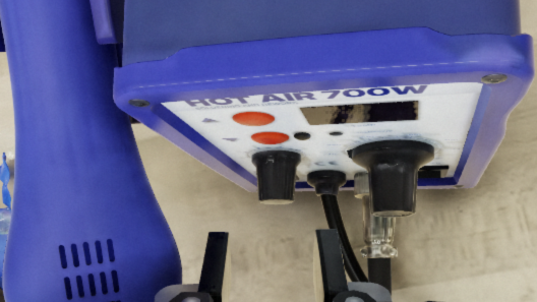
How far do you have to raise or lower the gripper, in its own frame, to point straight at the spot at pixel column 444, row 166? Up: 2.0cm
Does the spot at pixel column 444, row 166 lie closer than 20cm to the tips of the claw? Yes
